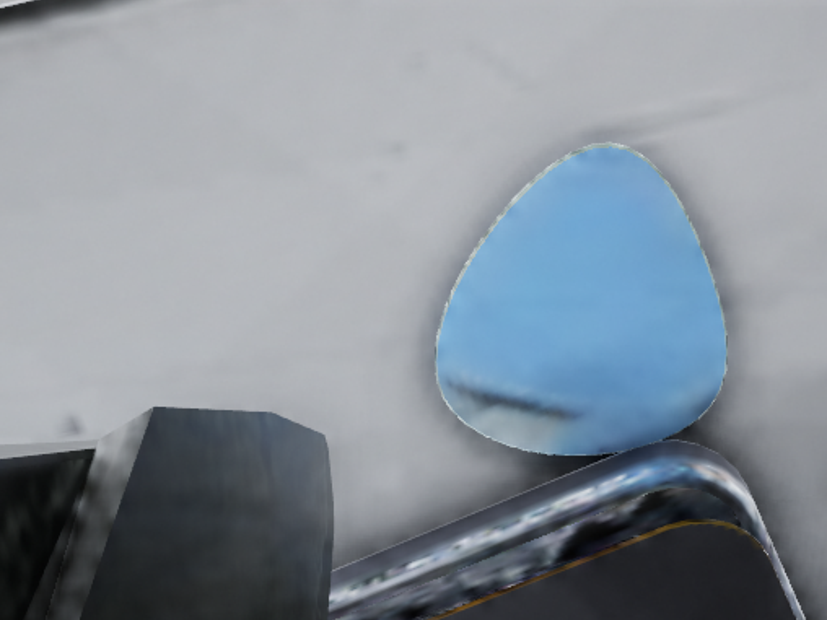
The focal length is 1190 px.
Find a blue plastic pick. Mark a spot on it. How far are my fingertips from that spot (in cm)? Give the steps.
Where the fingertips would meet: at (591, 413), depth ≈ 9.7 cm
Blue plastic pick: at (637, 355), depth ≈ 12.6 cm
Ahead = object depth - fingertip depth = 12.6 - 9.7 = 2.9 cm
Right of the fingertips ≈ 0.8 cm
Down from the fingertips ≈ -0.5 cm
Distance = √(ahead² + right² + down²) = √(2.9² + 0.8² + (-0.5)²) = 3.0 cm
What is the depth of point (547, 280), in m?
0.12
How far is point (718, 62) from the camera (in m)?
0.12
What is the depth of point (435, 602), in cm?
13.2
